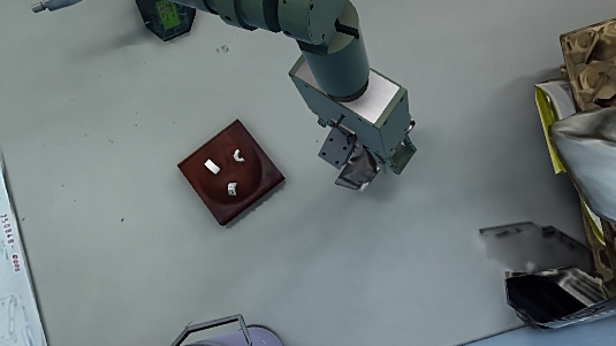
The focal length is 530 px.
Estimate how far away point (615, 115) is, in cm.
48.8
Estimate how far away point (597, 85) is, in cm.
54.5
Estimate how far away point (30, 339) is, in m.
0.69
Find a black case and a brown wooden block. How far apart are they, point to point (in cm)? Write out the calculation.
Black case: at (557, 300), depth ≈ 59.5 cm
Brown wooden block: at (251, 189), depth ≈ 68.1 cm
Offset in the image plane ≈ 38.0 cm
Depth offset = 68.1 - 59.5 = 8.6 cm
Distance = sqrt(offset in the image plane^2 + depth offset^2) = sqrt(38.0^2 + 8.6^2) = 39.0 cm
